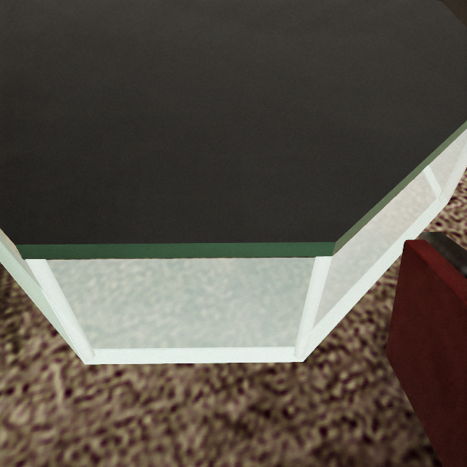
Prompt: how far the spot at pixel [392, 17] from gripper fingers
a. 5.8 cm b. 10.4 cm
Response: b.

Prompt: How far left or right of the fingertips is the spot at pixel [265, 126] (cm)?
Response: 1.7 cm right

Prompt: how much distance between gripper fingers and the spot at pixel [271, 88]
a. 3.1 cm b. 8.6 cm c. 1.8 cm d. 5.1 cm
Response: d.

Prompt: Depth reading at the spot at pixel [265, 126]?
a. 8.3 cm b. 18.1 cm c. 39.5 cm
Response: a.

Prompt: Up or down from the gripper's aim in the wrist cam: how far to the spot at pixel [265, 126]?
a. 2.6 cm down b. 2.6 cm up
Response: b.

